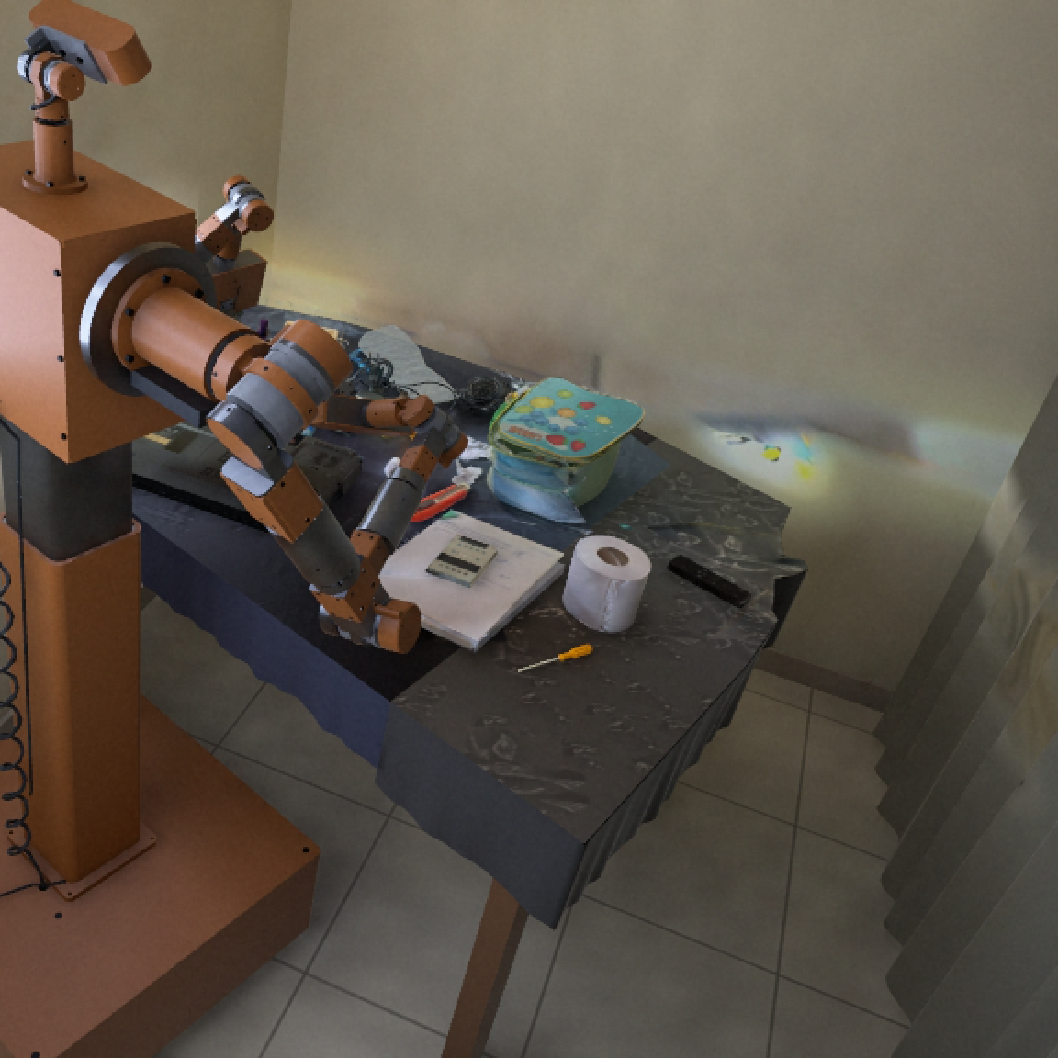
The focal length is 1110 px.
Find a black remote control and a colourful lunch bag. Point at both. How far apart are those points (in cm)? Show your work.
Black remote control: pixel (739, 596), depth ≈ 178.8 cm
Colourful lunch bag: pixel (566, 412), depth ≈ 195.1 cm
Gap across the image ≈ 40.1 cm
Depth gap = 195.1 - 178.8 = 16.3 cm
Straight-line distance = √(gap across the image² + depth gap²) = √(40.1² + 16.3²) = 43.3 cm
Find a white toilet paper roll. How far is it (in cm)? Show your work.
Pixel: (594, 597)
Edge pixels: (590, 628), (619, 538)
Span in the image = √((619 - 590)² + (628 - 538)²) = 95 px
Real span ≈ 14.6 cm
Depth = focal length · real span / span in the image = 1110 · 14.6 / 95 = 170.6 cm
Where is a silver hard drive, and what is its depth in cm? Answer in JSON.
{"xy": [469, 553], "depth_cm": 173.2}
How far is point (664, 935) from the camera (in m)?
2.146
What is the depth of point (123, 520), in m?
1.447
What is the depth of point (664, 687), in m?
1.605
